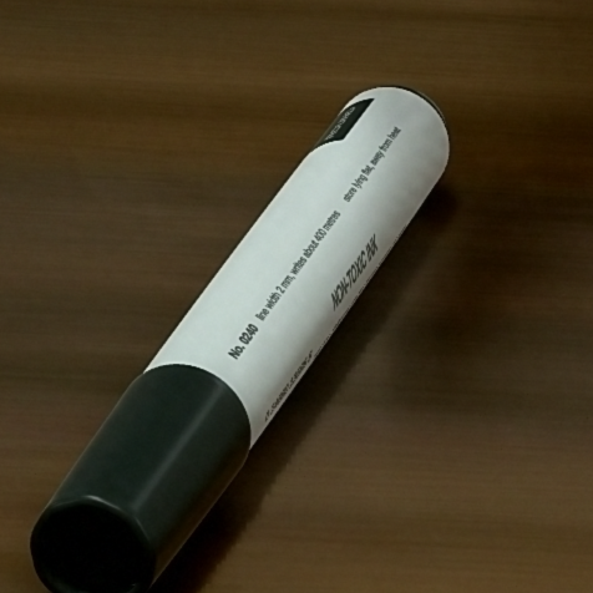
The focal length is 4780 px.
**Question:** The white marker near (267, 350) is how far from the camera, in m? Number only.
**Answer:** 0.590

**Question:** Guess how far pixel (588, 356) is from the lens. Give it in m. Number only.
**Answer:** 0.632

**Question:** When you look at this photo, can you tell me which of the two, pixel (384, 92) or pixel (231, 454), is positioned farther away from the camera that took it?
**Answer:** pixel (384, 92)

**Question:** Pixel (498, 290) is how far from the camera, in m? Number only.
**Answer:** 0.649

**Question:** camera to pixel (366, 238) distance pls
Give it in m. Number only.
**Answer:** 0.629

